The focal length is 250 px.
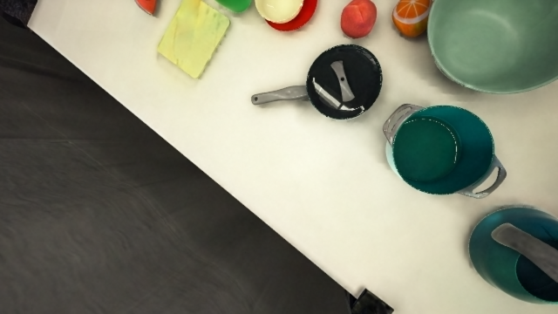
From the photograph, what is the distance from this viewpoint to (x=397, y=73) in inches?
15.62

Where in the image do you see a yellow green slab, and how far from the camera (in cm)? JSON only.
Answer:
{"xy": [192, 21], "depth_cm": 47.0}

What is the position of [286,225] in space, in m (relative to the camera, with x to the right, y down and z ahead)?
(0.013, 0.123, 0.454)

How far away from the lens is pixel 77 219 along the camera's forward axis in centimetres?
49.4

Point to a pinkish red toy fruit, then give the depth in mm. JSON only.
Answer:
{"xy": [354, 15], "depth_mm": 360}

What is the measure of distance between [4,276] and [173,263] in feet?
0.907

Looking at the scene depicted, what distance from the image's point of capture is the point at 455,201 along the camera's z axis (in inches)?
15.17

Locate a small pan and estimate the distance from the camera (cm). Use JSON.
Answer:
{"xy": [285, 95], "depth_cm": 41.6}

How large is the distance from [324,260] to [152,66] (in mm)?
495

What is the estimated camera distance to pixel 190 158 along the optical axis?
1.627 ft

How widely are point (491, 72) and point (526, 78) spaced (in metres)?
0.049

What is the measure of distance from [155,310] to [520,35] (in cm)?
70.5

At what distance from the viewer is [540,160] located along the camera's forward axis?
0.356m

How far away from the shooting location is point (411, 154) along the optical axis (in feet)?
1.294

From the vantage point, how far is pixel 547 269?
0.262 metres

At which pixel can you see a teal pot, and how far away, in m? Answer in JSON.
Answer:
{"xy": [419, 150], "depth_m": 0.391}

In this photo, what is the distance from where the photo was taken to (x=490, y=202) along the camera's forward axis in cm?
37.4

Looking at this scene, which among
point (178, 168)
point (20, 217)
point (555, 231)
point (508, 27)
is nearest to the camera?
point (555, 231)

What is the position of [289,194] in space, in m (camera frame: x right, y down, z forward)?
(0.018, 0.066, 0.450)

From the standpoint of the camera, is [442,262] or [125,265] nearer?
[442,262]

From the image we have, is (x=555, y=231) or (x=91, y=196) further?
(x=91, y=196)
